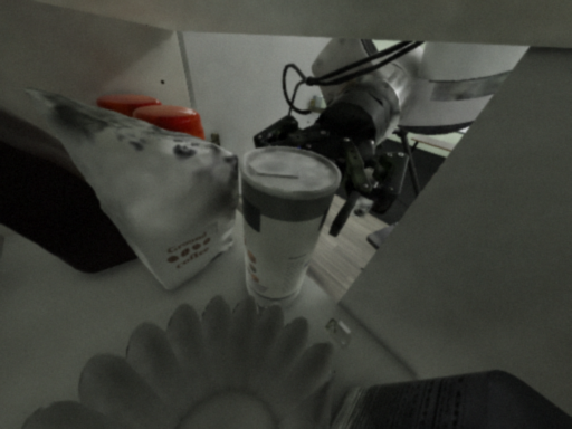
### whats closer to the camera point (454, 372) or point (487, 355)
It's point (487, 355).

### Range to the silver foil bag at (184, 175)?
I'd estimate 14.5 cm.

### Which has the larger depth value, point (449, 51) or point (466, 168)?
Point (449, 51), by depth.

